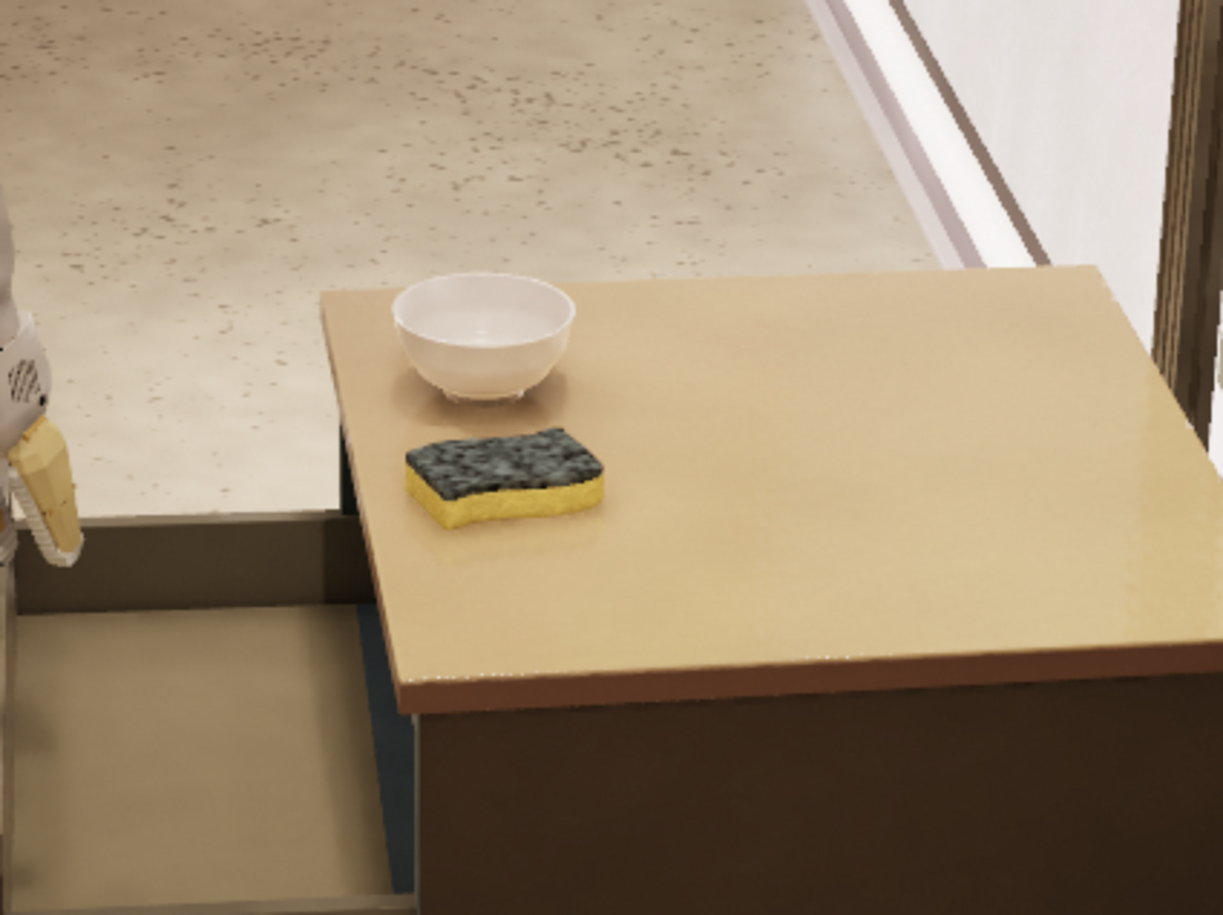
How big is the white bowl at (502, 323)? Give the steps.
Physical size ~ 11.0 cm
Opposite edges: (400, 340), (566, 340)
Size in pixels = 566 - 400 = 166 px
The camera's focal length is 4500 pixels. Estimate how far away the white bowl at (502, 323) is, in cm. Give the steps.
Depth = focal length * physical size / size in pixels = 4500 * 11.0 / 166 = 298.2 cm
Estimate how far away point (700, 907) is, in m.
2.800
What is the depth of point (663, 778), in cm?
275.3
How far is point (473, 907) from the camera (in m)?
2.768
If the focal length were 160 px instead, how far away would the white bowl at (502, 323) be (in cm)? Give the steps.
Depth = focal length * physical size / size in pixels = 160 * 11.0 / 166 = 10.6 cm
